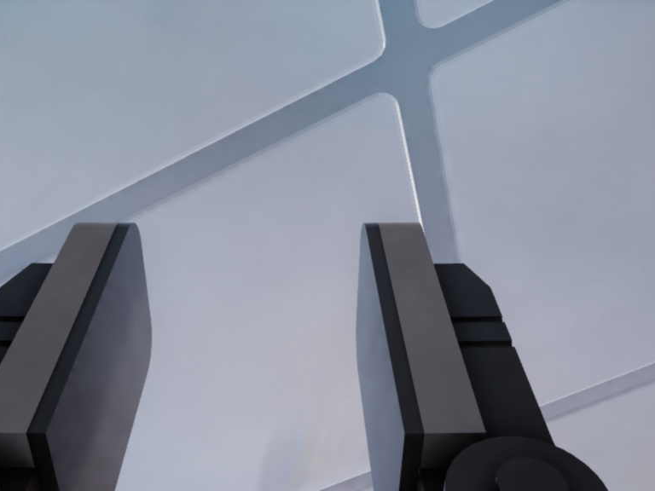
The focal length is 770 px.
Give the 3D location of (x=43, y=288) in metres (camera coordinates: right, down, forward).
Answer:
(-0.029, 0.004, 0.079)

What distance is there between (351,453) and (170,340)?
6.3 centimetres

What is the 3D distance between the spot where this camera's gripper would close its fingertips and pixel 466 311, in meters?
0.03

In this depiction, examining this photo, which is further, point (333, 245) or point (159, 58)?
point (333, 245)

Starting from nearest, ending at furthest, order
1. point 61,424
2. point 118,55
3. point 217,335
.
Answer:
point 61,424, point 118,55, point 217,335

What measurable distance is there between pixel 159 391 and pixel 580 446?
11.8 centimetres

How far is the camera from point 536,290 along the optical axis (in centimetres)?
18.5

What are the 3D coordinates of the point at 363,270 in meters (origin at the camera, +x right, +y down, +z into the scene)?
(0.004, 0.003, 0.093)

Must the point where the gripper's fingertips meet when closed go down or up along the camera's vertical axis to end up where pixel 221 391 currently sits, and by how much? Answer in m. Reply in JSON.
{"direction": "down", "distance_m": 0.029}

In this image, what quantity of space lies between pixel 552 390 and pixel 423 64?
10.1 cm

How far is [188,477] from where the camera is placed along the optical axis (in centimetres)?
21.3

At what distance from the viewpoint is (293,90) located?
0.492 feet

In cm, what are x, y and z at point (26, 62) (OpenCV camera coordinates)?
(-5.6, -3.4, 14.2)

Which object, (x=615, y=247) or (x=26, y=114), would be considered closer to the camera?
(x=26, y=114)

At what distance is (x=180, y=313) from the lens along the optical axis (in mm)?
179

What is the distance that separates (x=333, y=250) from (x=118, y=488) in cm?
9.8

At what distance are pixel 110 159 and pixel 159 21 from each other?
0.101 ft

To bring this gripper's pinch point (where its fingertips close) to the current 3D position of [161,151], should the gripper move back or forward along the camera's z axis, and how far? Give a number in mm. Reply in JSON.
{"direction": "forward", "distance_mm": 61}

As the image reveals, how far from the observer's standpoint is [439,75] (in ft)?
0.50

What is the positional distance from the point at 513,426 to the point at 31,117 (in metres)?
0.12

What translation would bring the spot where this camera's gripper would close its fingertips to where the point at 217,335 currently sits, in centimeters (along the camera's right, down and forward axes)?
(-1.7, 1.3, 9.0)

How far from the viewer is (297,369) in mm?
193

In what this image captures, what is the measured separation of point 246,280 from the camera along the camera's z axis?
17.5 centimetres

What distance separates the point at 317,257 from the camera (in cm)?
17.4

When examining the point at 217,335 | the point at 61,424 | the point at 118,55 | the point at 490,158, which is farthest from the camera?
the point at 217,335

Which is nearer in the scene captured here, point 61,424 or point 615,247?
point 61,424

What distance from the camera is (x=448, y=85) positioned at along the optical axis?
0.15 m
